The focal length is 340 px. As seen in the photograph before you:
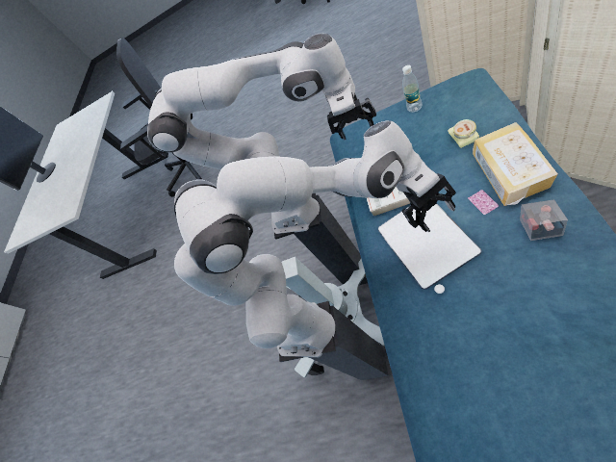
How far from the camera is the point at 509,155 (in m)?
1.115

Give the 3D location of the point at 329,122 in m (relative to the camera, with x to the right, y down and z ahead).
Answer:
(0.067, -0.334, 1.064)

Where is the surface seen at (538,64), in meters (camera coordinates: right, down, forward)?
(1.006, -0.729, 1.504)

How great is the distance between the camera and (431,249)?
114.6 cm

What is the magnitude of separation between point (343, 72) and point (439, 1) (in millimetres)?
1154

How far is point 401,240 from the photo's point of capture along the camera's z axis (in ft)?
3.963

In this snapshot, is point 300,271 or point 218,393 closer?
point 300,271

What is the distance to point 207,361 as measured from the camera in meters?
2.177

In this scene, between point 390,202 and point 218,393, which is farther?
point 218,393

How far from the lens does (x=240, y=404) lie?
194.9cm

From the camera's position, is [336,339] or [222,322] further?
[222,322]

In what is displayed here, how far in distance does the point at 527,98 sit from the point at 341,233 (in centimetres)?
136.6

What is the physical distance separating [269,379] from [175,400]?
666 mm

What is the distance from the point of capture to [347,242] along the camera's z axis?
175.0 centimetres

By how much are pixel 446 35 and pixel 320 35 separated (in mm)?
1277

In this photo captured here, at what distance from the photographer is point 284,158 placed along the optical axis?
67.2 cm

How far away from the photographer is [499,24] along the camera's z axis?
1.709 m

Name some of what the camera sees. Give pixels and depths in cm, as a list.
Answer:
- clear plastic box (541,220): 96.5 cm
- orange tissue pack (504,171): 109.5 cm
- pink rectangle (485,207): 114.1 cm
- clear water bottle (408,91): 137.9 cm
